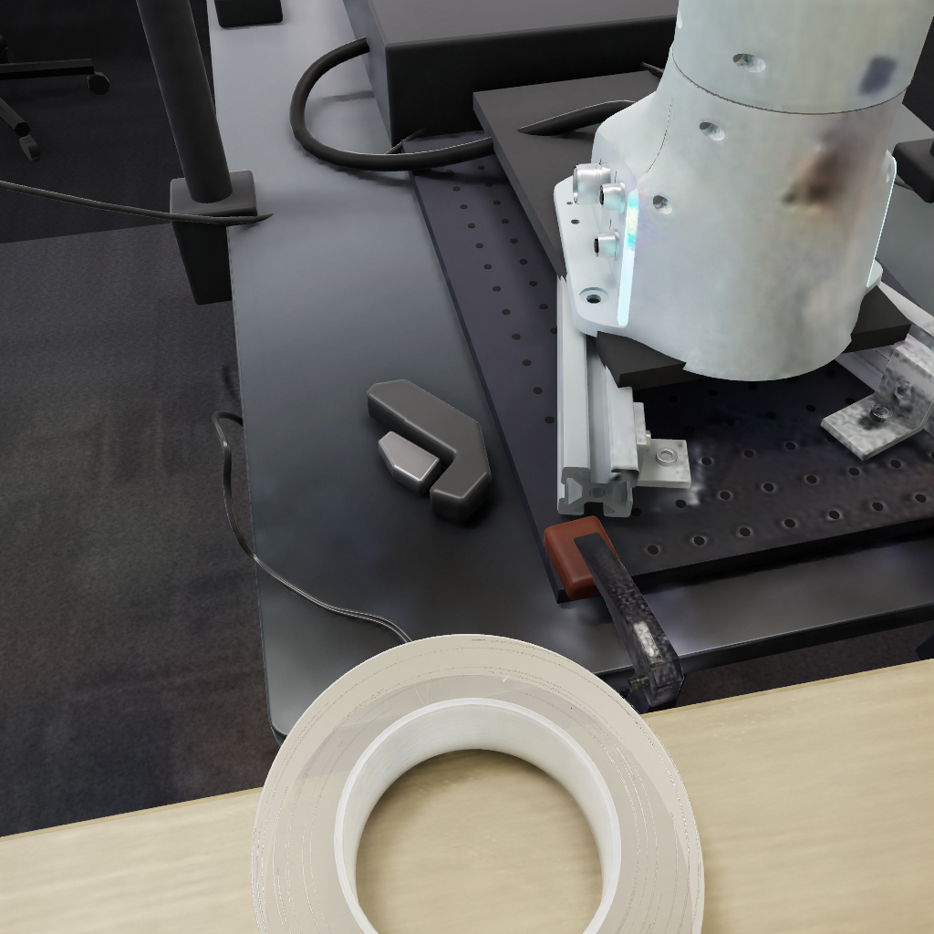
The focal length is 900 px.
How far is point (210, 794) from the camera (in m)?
1.137
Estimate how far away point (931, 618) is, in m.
0.467
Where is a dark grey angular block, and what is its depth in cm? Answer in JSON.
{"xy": [451, 431], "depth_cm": 50.8}
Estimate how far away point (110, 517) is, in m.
1.453
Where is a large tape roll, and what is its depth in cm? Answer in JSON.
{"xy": [465, 705], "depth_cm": 27.8}
